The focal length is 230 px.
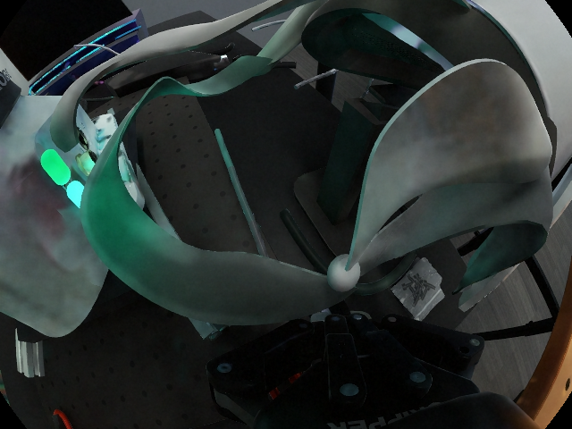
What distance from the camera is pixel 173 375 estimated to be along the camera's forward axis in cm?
12.4

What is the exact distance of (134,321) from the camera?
14.0cm

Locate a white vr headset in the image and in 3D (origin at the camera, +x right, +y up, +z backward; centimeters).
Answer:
(473, 105), at (2.9, 1.7, -2.5)

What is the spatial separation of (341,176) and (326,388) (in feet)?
0.400

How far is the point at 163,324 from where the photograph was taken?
0.464 feet

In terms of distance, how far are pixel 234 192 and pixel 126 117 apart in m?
0.123

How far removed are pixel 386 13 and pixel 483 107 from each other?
0.083 meters

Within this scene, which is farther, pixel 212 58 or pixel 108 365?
pixel 212 58

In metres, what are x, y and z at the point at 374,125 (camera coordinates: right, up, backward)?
(0.045, 0.045, -0.104)

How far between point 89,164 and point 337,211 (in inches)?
7.09

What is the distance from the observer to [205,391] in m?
0.121

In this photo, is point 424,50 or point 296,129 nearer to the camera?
point 424,50

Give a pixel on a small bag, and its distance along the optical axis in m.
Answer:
(420,299), 0.156 m

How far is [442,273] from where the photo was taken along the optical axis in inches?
6.77

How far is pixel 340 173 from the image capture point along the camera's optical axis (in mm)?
149

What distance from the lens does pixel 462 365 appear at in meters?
0.063

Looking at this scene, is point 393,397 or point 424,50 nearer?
point 393,397

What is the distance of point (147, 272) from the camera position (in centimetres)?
7.0

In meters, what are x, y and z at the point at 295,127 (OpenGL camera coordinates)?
(0.011, 0.098, -0.249)
